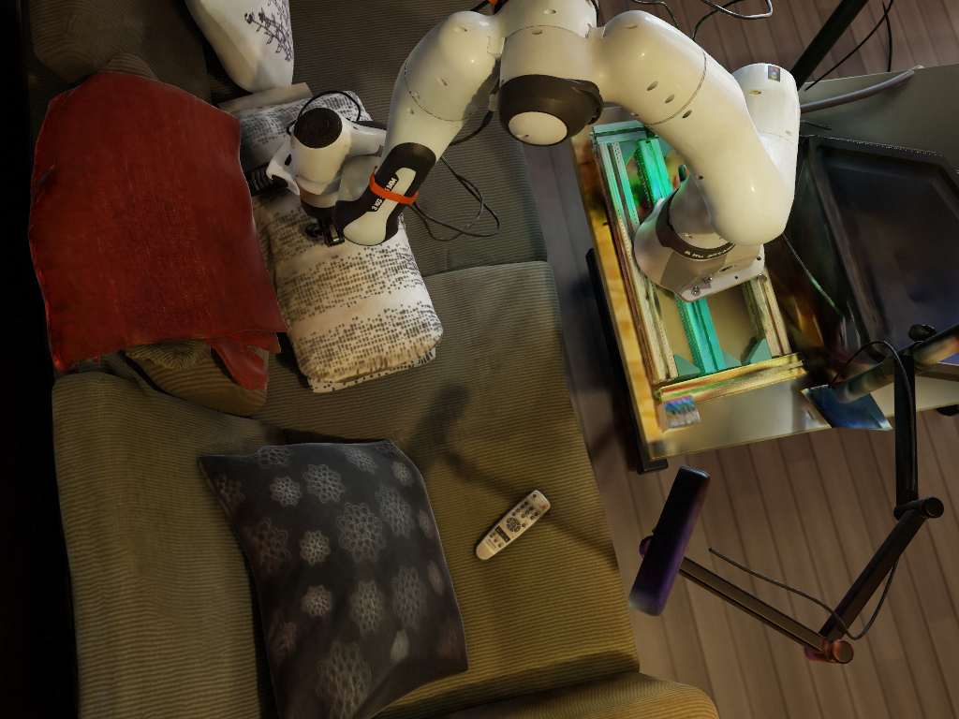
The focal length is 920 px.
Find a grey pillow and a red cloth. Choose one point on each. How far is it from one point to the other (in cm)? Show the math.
Grey pillow: pixel (369, 511), depth ≈ 151.3 cm
Red cloth: pixel (111, 159), depth ≈ 139.5 cm
Offset in the image plane ≈ 67.1 cm
Depth offset = 151.3 - 139.5 = 11.8 cm
Total distance = sqrt(offset in the image plane^2 + depth offset^2) = sqrt(67.1^2 + 11.8^2) = 68.1 cm
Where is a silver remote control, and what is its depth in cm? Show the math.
Pixel: (502, 533)
Edge pixels: (480, 559), (544, 495)
Span in the image = sqrt((544 - 480)^2 + (559 - 495)^2) = 91 px
Physical span ≈ 16.9 cm
Depth = focal length * physical span / span in the image = 920 * 16.9 / 91 = 170.9 cm
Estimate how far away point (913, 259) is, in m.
1.45
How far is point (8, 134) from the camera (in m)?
2.11
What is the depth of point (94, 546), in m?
1.24
